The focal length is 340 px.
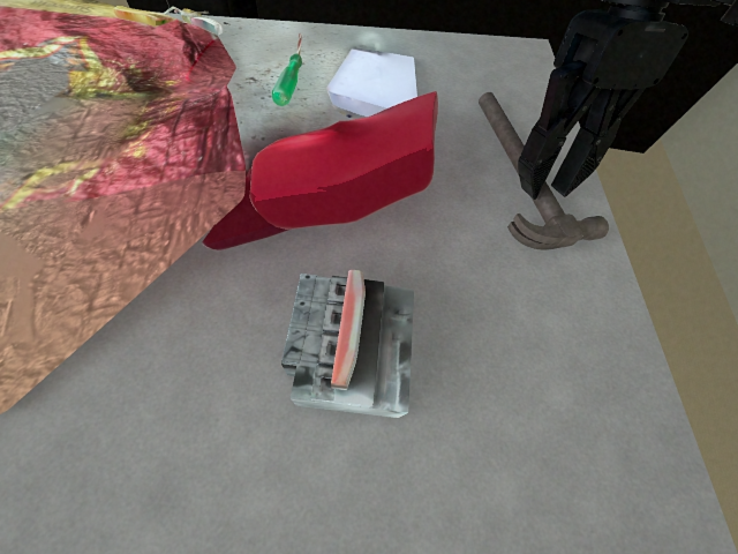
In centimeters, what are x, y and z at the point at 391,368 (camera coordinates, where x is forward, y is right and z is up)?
(26.0, 1.7, -7.1)

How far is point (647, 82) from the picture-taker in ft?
1.001

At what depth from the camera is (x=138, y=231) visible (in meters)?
0.324

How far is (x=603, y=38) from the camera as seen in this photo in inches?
10.80

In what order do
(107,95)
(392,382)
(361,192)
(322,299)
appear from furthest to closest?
(107,95) → (361,192) → (322,299) → (392,382)

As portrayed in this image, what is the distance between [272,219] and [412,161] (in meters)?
0.141

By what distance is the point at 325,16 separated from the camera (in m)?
1.528

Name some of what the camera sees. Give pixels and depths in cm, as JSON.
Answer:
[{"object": "grey blocky component", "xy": [346, 353], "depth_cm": 22.8}, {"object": "red angular block", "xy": [321, 162], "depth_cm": 32.9}]

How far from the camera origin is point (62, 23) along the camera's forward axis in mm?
480

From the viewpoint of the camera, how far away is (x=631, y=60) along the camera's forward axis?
0.937ft

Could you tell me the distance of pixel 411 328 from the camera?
0.907 ft

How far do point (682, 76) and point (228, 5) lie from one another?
6.538 ft

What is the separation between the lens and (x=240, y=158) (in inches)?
14.06

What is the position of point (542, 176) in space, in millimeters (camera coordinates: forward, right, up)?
(373, 193, 112)

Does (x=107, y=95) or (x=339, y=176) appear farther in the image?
(x=107, y=95)

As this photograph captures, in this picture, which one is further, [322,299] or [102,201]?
[102,201]

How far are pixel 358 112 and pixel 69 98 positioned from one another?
36.3cm

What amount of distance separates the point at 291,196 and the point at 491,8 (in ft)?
5.463
